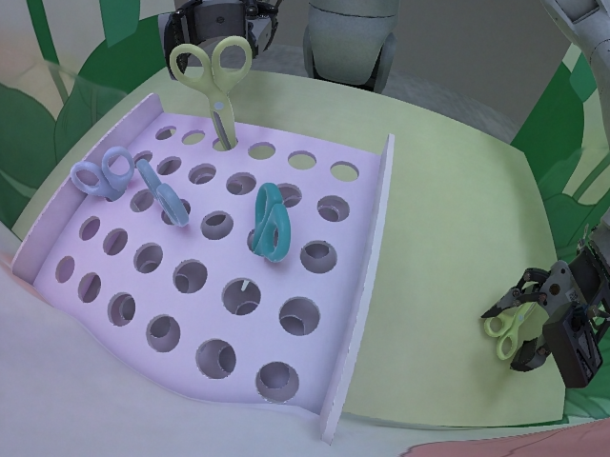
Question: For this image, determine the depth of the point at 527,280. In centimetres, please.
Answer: 21.0

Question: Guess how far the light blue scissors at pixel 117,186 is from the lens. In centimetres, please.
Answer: 19.5

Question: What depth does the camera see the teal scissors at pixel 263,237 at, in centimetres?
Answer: 17.1

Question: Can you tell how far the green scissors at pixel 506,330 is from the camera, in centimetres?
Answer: 24.7

